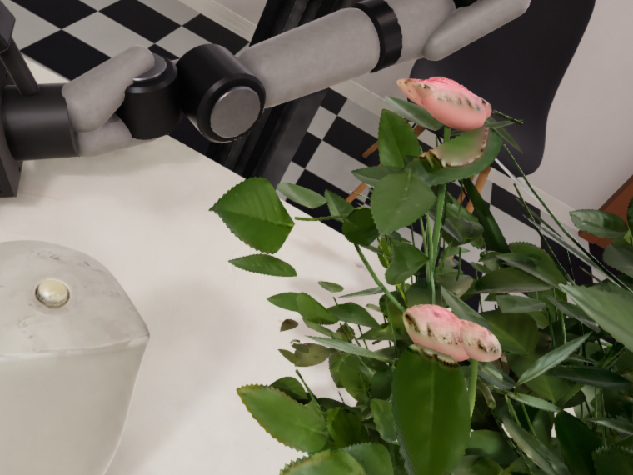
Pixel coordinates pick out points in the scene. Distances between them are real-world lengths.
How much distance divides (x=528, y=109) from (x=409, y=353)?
1.92 meters

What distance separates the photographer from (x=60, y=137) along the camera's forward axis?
461mm

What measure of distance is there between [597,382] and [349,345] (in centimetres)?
7.8

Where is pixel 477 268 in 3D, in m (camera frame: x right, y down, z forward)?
(0.077, 0.015, 0.304)

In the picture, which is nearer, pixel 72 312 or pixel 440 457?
pixel 440 457

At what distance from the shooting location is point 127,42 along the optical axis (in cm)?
212.3

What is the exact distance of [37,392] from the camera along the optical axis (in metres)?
0.21

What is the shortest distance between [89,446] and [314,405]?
0.09 metres

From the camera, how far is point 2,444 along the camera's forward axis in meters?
0.23

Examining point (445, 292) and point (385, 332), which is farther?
point (385, 332)

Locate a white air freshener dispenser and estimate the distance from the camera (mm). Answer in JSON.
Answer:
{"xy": [28, 434], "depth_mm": 227}

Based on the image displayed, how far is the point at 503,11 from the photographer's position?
57.4 centimetres

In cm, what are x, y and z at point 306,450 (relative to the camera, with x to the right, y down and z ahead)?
(-0.4, 8.0, 23.8)

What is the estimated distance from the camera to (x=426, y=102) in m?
0.21

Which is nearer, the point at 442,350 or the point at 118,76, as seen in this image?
the point at 442,350

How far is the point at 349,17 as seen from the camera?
550 mm

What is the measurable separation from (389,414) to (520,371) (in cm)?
5.9

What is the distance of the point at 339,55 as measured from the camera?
0.54 metres
